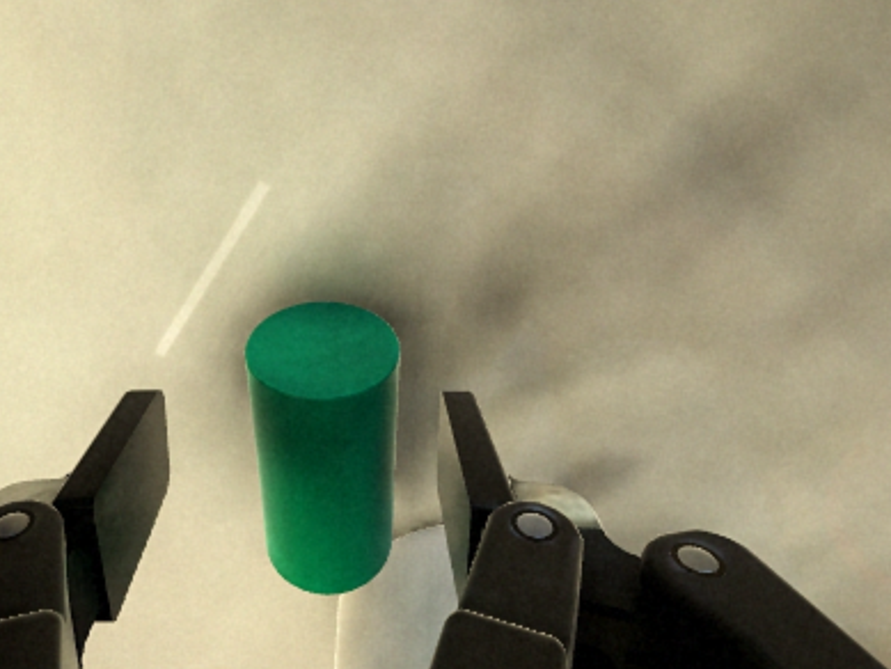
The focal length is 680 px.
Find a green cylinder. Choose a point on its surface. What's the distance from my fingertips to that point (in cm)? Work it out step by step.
Where the fingertips would meet: pixel (296, 427), depth ≈ 13.8 cm
Green cylinder: pixel (324, 518), depth ≈ 13.8 cm
Forward = object depth − fingertip depth = 13.8 − 13.8 = 0.0 cm
Right of the fingertips ≈ 0.6 cm
Down from the fingertips ≈ 1.8 cm
Straight-line distance = √(forward² + right² + down²) = √(0.0² + 0.6² + 1.8²) = 1.9 cm
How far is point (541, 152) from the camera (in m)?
0.128
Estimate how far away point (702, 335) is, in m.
0.151
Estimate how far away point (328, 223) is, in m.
0.137
